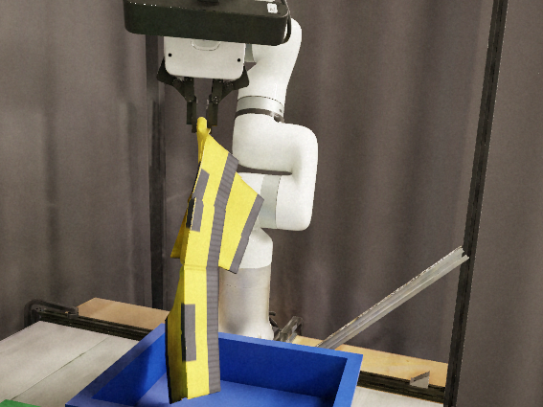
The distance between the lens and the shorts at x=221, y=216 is 0.76 m.
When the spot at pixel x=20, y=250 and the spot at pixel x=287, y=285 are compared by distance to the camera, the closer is the spot at pixel x=20, y=250.
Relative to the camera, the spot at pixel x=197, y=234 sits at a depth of 0.71 m.
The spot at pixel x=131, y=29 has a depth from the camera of 0.61 m.
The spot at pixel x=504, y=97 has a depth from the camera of 1.35 m.
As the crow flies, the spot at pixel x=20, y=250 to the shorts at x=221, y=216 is 0.60 m.
